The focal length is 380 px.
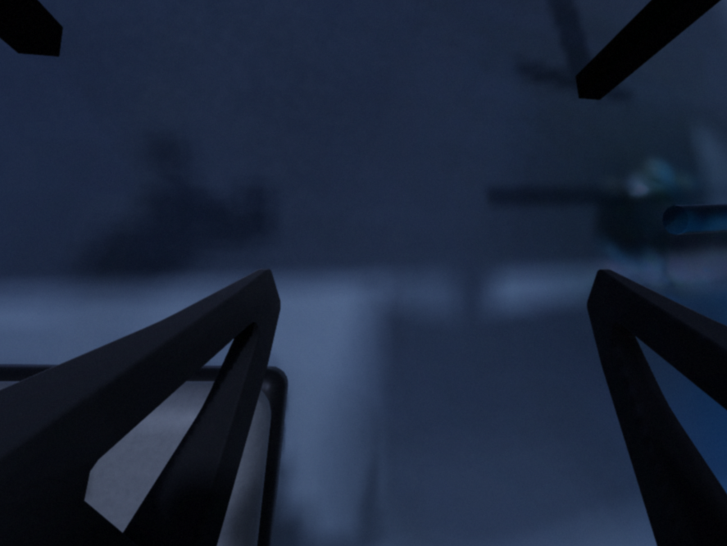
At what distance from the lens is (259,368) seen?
10.6cm

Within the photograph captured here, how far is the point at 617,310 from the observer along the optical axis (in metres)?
0.085

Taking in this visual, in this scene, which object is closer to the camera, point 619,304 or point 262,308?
point 619,304

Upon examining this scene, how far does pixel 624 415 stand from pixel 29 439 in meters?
0.106

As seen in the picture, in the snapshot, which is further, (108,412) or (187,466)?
(187,466)

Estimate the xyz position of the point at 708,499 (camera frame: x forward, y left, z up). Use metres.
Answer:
(0.071, -0.070, -0.046)

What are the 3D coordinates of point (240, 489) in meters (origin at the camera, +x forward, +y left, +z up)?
(0.407, 0.108, -0.200)

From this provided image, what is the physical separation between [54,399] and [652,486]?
0.107 metres

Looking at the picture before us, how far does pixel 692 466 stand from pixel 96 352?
4.50 inches

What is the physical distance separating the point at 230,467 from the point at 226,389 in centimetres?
1.7

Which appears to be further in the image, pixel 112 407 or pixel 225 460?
pixel 225 460

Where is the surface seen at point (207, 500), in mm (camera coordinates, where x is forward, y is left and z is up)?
(88, 30, -45)

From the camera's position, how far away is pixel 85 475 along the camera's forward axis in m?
0.060

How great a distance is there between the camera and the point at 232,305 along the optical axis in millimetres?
91

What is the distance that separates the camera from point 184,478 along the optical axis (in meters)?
0.091

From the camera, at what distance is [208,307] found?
8.5cm

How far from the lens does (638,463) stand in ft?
0.266

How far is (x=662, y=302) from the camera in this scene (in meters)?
0.071

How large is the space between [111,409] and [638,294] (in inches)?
3.83

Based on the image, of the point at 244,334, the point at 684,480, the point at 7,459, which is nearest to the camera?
the point at 7,459

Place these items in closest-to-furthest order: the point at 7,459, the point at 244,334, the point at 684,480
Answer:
the point at 7,459
the point at 684,480
the point at 244,334

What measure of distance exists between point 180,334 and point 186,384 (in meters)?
0.401

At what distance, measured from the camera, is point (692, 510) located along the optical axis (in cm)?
7.0
